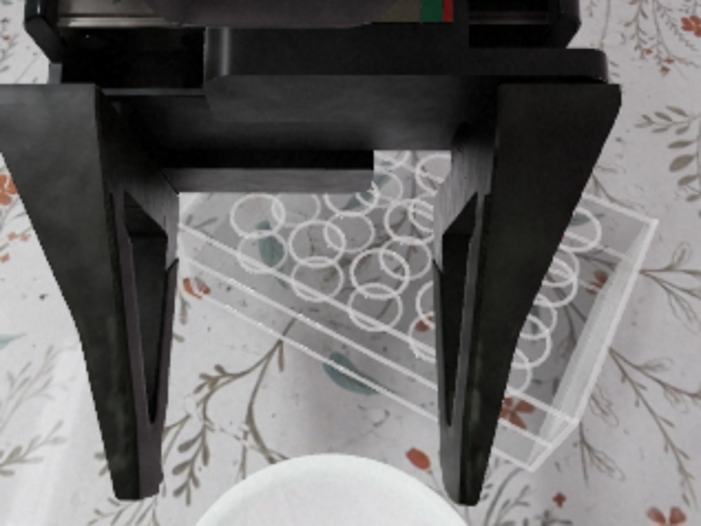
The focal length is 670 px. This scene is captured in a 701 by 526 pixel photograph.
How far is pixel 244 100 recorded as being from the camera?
0.403ft

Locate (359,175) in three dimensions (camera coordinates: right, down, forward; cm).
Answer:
(0.0, -2.1, 16.6)

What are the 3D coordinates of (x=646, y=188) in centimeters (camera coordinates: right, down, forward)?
(11.6, -2.9, 27.9)

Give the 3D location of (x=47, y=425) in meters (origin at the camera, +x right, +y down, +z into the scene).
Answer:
(-0.102, 0.054, 0.211)

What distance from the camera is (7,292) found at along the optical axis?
0.781 feet

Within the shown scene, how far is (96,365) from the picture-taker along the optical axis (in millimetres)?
120

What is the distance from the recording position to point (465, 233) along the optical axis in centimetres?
16.2

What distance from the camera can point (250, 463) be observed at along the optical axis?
0.683ft

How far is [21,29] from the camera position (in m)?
0.320

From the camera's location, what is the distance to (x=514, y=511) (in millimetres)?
205

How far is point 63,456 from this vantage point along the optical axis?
0.206 m

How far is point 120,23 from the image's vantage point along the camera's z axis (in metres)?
0.121
